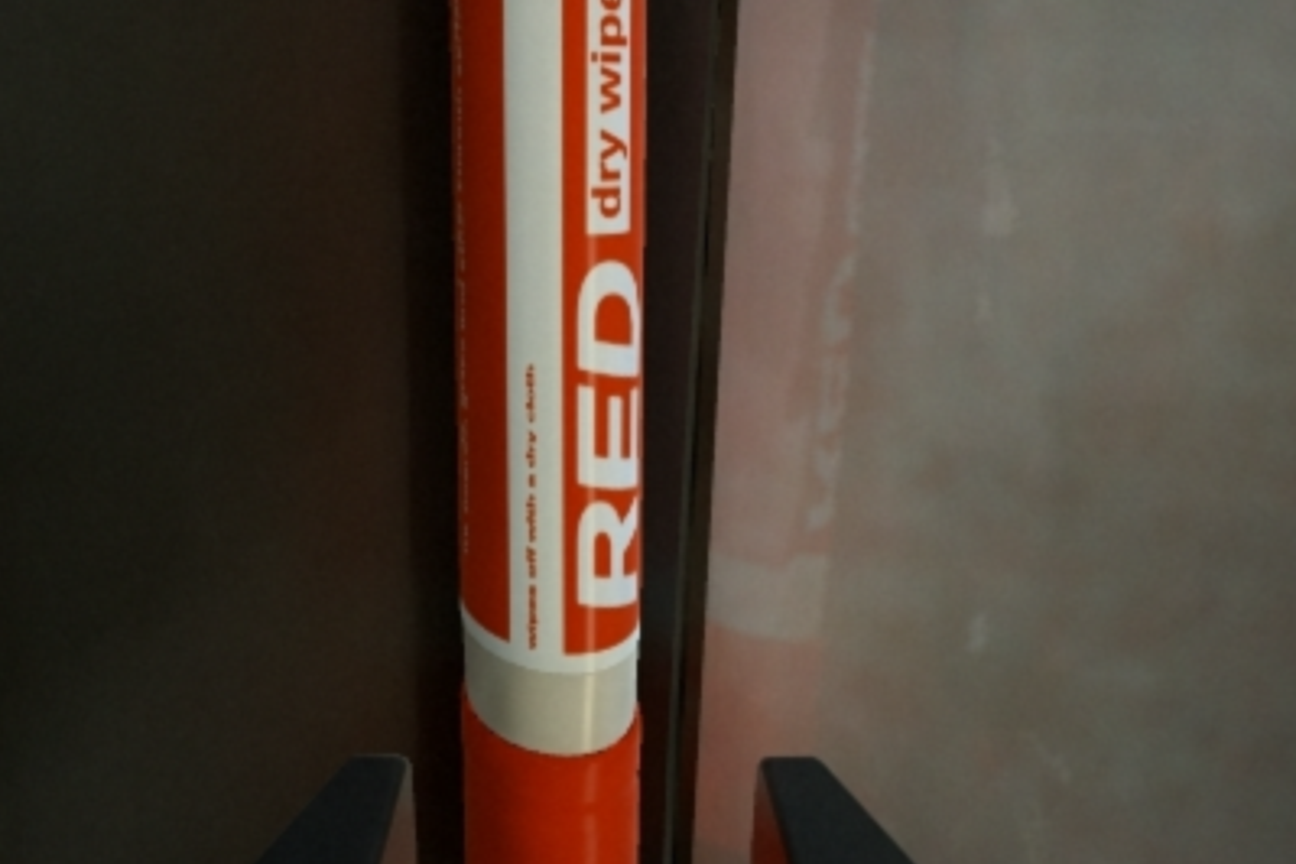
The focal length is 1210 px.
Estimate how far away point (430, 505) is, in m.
0.12
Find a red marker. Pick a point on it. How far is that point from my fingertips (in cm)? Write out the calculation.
Where the fingertips would meet: at (584, 816), depth: about 8.5 cm
Red marker: at (524, 186), depth: about 10.5 cm
Ahead = object depth - fingertip depth = 10.5 - 8.5 = 2.0 cm
Right of the fingertips: about -0.5 cm
Down from the fingertips: about -4.7 cm
Total distance = sqrt(ahead^2 + right^2 + down^2) = sqrt(2.0^2 + (-0.5)^2 + (-4.7)^2) = 5.1 cm
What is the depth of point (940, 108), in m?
0.11
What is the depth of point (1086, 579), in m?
0.11
